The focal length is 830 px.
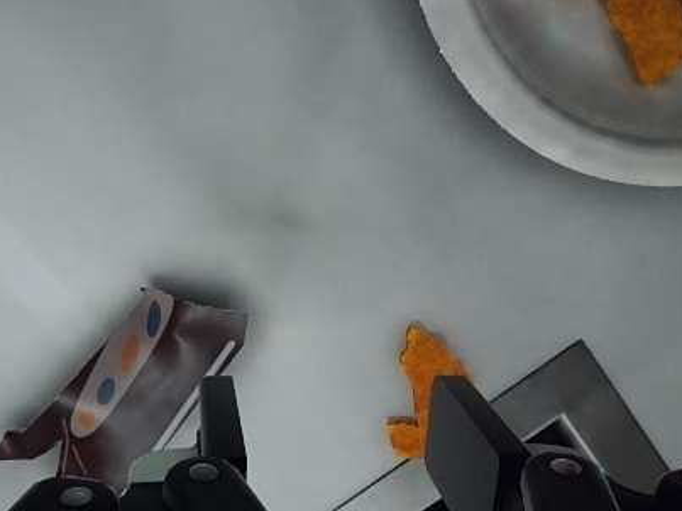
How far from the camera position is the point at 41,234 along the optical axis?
213 mm

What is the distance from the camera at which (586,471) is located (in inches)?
5.10

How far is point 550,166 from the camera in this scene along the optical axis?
0.236m

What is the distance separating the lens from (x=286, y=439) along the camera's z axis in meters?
0.242

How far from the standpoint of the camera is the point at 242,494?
0.114 metres

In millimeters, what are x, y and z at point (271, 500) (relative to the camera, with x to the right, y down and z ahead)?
(-21, 75, 246)

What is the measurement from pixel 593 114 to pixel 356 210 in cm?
6.3

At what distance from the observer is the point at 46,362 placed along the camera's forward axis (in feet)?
0.727

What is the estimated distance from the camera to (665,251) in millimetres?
250

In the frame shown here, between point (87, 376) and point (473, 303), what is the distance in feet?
0.361

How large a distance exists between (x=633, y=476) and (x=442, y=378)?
128mm

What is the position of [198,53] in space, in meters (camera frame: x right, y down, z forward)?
(-0.036, -0.050, 0.210)

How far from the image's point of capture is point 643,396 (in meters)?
0.261

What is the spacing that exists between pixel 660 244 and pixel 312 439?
0.113m

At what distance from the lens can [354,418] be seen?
0.244 meters

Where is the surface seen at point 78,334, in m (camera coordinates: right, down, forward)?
(-0.073, 0.022, 0.221)

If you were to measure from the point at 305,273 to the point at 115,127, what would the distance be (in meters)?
0.064

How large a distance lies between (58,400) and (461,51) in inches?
5.28
